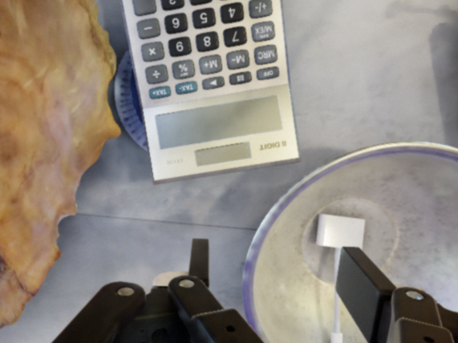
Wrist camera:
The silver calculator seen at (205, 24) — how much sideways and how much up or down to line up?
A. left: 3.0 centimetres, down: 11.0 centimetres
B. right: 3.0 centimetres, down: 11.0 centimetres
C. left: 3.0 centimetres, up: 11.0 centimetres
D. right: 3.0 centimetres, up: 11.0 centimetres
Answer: C
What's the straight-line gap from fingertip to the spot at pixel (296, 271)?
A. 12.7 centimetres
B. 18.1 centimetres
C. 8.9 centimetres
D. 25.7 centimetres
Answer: B
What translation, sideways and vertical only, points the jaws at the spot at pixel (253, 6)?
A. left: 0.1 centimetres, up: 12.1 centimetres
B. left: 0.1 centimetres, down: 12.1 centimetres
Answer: A
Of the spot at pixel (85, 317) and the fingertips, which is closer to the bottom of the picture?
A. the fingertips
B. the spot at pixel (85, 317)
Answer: B
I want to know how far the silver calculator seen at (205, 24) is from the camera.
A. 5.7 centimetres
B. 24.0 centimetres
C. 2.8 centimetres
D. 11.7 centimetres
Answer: B
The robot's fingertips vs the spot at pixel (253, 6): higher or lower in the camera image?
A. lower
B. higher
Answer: A
